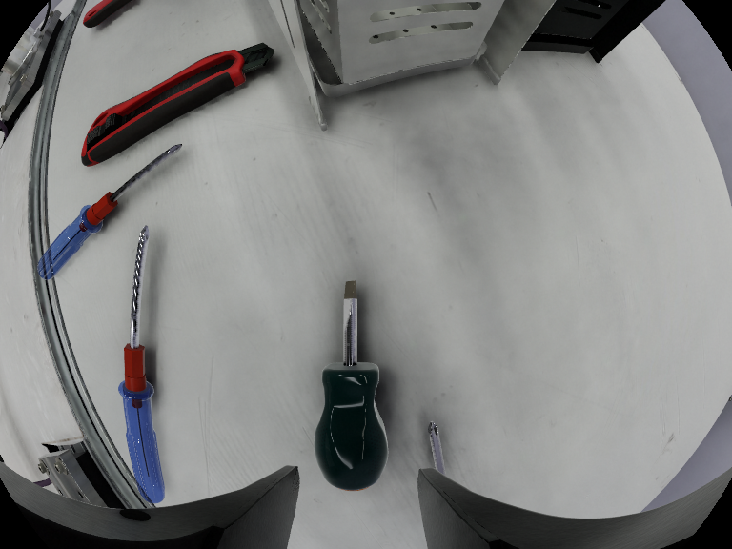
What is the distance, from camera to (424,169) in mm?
137

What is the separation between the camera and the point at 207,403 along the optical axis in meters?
0.14

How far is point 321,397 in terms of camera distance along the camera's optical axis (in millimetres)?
136

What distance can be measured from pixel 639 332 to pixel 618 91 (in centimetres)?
19.3

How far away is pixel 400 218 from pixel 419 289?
35 millimetres

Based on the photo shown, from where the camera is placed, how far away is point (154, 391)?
0.442 feet

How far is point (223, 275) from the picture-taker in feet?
0.45

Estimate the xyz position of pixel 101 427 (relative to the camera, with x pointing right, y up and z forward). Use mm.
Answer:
(-225, -130, 146)

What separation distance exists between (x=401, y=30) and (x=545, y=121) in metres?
0.10

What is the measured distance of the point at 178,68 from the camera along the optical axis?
0.14 m

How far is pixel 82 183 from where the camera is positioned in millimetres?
135

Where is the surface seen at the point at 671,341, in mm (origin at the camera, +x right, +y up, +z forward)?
(254, -56, 138)

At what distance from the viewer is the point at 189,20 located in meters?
0.14

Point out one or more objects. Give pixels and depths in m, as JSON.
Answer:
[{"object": "green stubby screwdriver", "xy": [336, 444], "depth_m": 0.104}]

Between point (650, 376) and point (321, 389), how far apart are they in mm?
247
